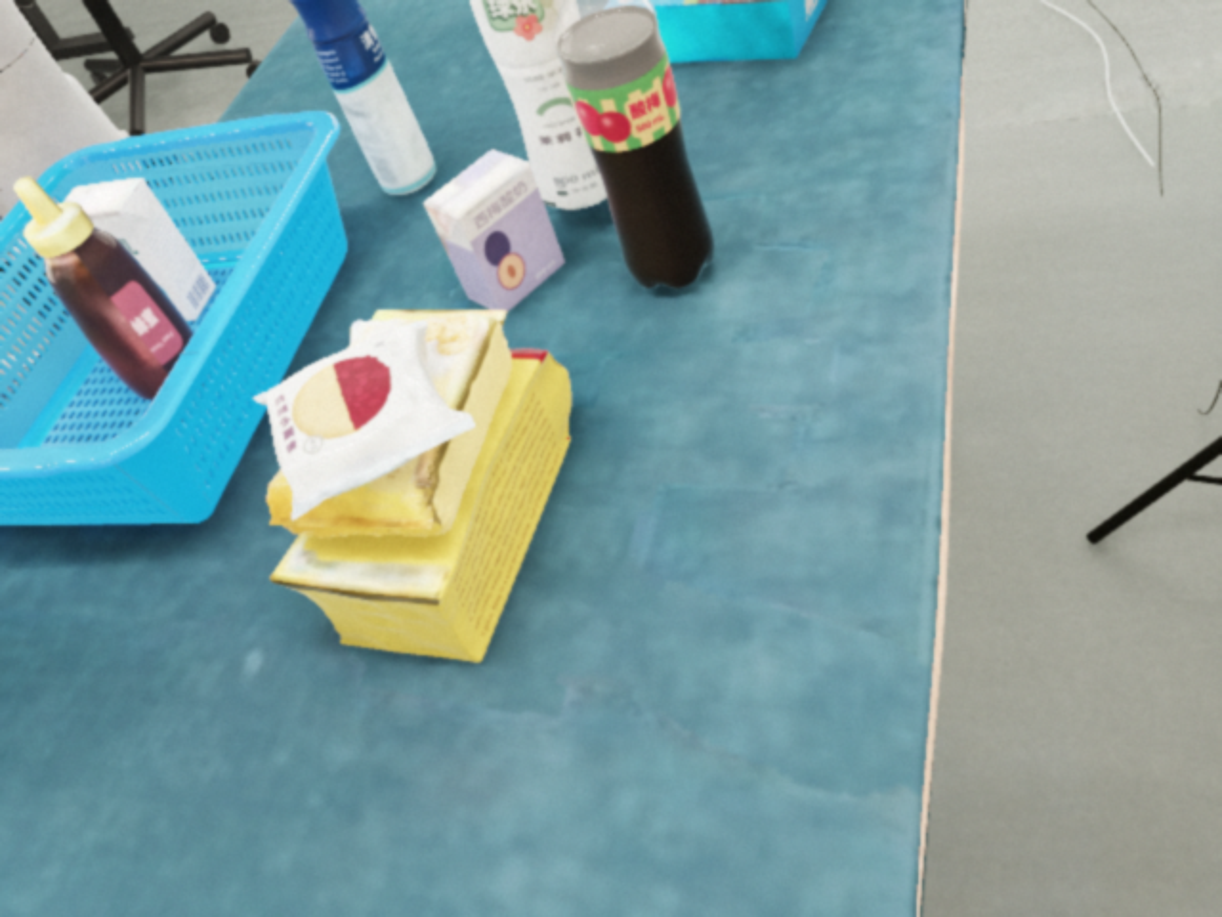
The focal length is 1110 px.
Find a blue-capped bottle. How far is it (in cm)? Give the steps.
Location: (411, 169)
Endpoints: (344, 40), (416, 190)
Size in pixels = √((416 − 344)² + (190 − 40)²) = 166 px
Physical size ≈ 13.2 cm
Depth = focal length × physical size / size in pixels = 1110 × 13.2 / 166 = 88.3 cm
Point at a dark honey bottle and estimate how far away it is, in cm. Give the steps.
Location: (144, 341)
Endpoints: (86, 339), (156, 283)
Size in pixels = √((156 − 86)² + (339 − 283)²) = 90 px
Physical size ≈ 6.0 cm
Depth = focal length × physical size / size in pixels = 1110 × 6.0 / 90 = 74.0 cm
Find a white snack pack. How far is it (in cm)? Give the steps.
Location: (403, 411)
Endpoints: (277, 454), (431, 377)
Size in pixels = √((431 − 277)² + (454 − 377)²) = 172 px
Physical size ≈ 8.0 cm
Depth = focal length × physical size / size in pixels = 1110 × 8.0 / 172 = 51.6 cm
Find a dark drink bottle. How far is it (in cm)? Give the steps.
Location: (648, 144)
Endpoints: (591, 152), (682, 128)
Size in pixels = √((682 − 591)² + (152 − 128)²) = 94 px
Physical size ≈ 5.7 cm
Depth = focal length × physical size / size in pixels = 1110 × 5.7 / 94 = 67.3 cm
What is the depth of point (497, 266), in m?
0.754
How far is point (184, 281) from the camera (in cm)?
85.8
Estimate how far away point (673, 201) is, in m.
0.692
